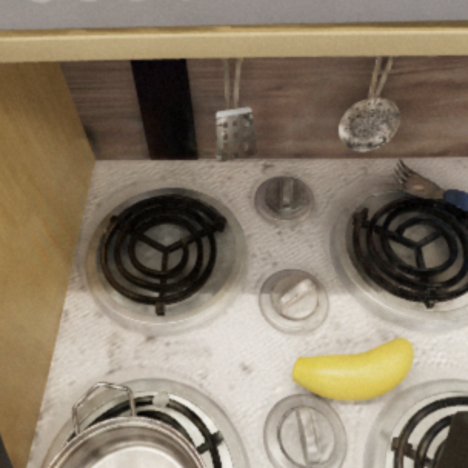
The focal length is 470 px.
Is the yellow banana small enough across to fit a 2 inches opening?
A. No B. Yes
B. Yes
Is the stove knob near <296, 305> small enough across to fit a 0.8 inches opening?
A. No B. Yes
A. No
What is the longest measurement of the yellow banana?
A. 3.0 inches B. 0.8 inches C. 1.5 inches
A. 3.0 inches
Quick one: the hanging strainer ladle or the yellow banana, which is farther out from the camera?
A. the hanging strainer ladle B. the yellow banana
A. the hanging strainer ladle
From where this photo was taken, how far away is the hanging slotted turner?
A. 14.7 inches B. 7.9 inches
A. 14.7 inches
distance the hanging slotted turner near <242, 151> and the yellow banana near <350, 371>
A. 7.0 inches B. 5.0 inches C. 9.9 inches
A. 7.0 inches
